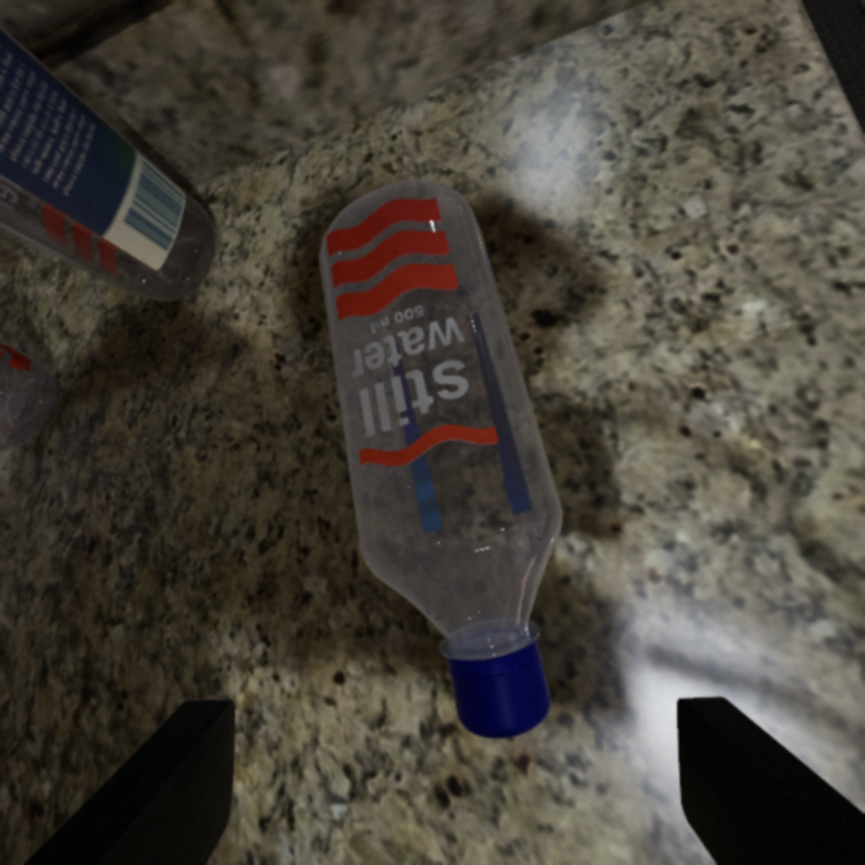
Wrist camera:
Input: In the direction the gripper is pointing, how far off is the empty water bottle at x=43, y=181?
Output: Along the gripper's pointing direction, the empty water bottle at x=43, y=181 lies ahead of the fingertips by 6.2 cm.
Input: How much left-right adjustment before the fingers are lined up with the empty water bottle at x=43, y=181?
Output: Laterally, the empty water bottle at x=43, y=181 lies away from the gripper tips by 16.5 cm to the left.
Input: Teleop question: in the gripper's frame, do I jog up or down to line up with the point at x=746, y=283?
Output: To aim directly at the point at x=746, y=283, the end effector must shift, in its own frame, up.
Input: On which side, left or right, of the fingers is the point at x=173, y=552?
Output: Measured against the claw, the point at x=173, y=552 lies left.
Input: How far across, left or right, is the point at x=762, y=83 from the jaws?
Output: The left/right gap between the gripper fingers and the point at x=762, y=83 measures 14.0 cm to the right.
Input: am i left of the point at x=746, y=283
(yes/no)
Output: yes
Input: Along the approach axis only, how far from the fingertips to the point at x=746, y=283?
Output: Along the gripper's pointing direction, the point at x=746, y=283 lies ahead of the fingertips by 6.0 cm.
